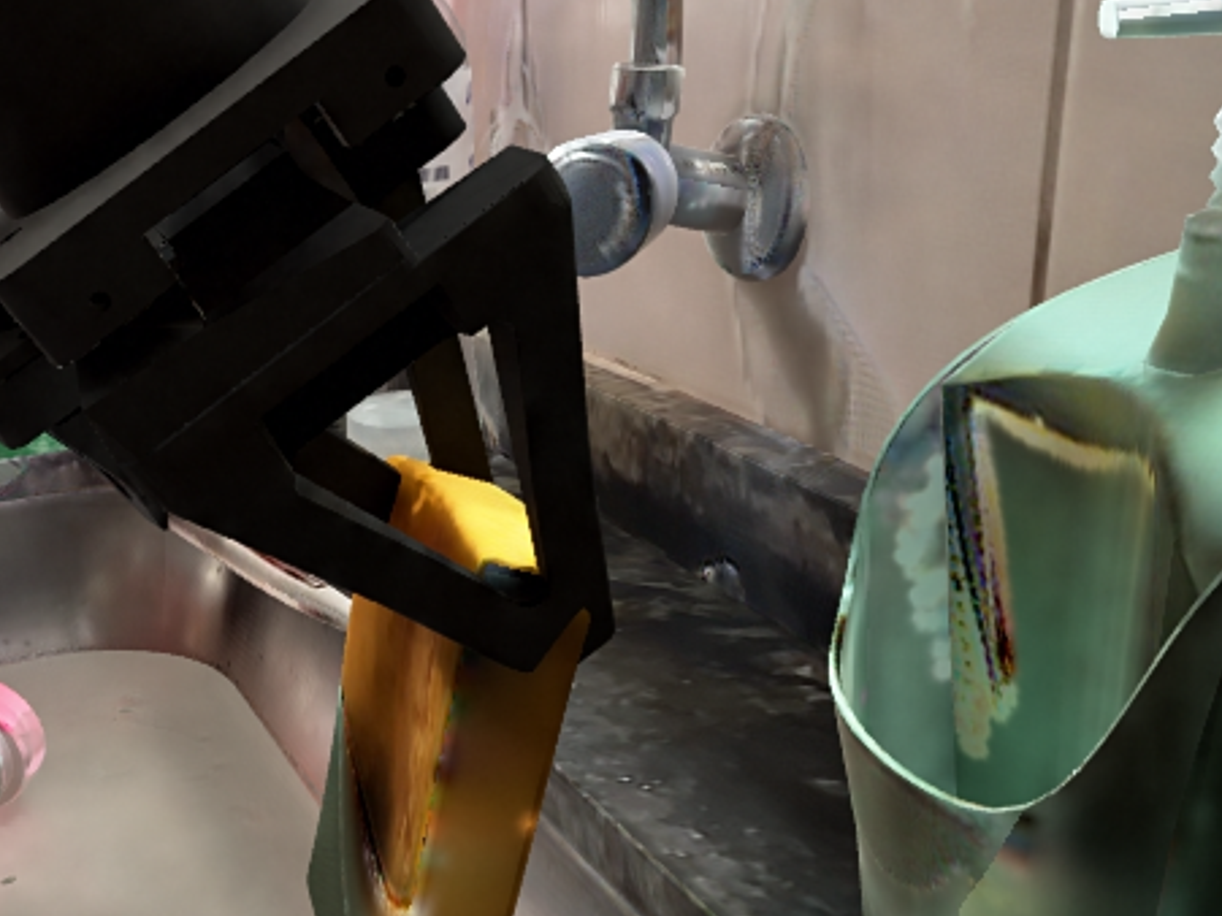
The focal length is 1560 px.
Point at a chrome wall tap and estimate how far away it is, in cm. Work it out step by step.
Position in the image: (760, 174)
Edge pixels: (612, 73), (802, 238)
Span in pixels = √((802 - 612)² + (238 - 73)²) = 252 px
Physical span ≈ 8.2 cm
Depth = focal length × physical span / span in pixels = 1560 × 8.2 / 252 = 50.8 cm
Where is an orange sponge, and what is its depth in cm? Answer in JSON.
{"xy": [424, 819], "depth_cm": 24.6}
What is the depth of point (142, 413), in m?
0.19
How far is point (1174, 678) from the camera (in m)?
0.23
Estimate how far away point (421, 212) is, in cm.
21.2
